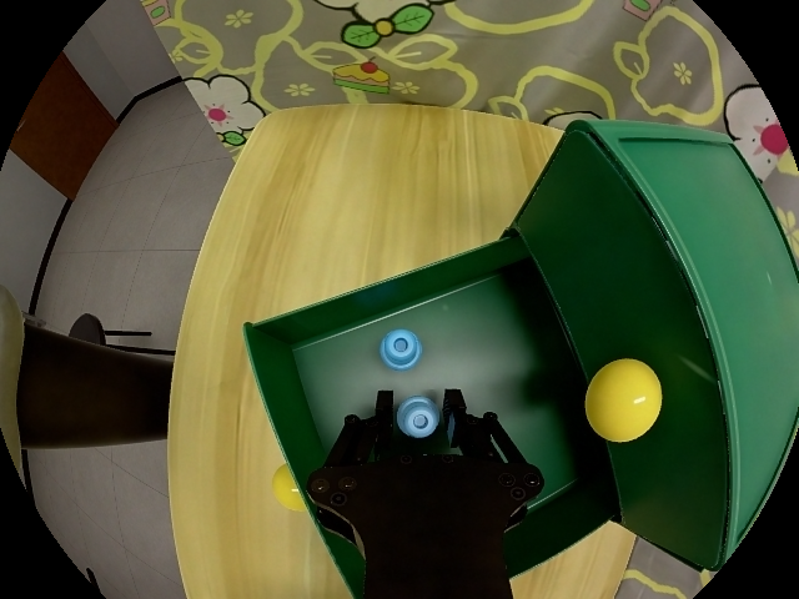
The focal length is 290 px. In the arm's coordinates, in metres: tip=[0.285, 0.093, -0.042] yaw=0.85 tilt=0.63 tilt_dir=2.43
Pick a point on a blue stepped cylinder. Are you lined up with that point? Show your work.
Blue stepped cylinder: at (393, 347)
Spot straight below the gripper: (417, 397)
Gap right in the image: about -0.014 m
Gap up in the image: about 0.029 m
Image right, in the arm's axes = (cos(yaw), sin(yaw)) = (cos(0.85), sin(0.85)) = (0.660, 0.751)
Image up, in the arm's axes = (-sin(yaw), cos(yaw)) = (-0.751, 0.660)
Move = gap right * image right + gap up * image up = -0.014 * (0.660, 0.751) + 0.029 * (-0.751, 0.660) = (-0.031, 0.009) m
New position = tip + move = (0.285, 0.093) + (-0.031, 0.009) = (0.254, 0.102) m
Distance to move = sqrt((-0.031)^2 + 0.009^2) = 0.032 m
Lined up (within 0.02 m)? 0.032 >= 0.02, so no
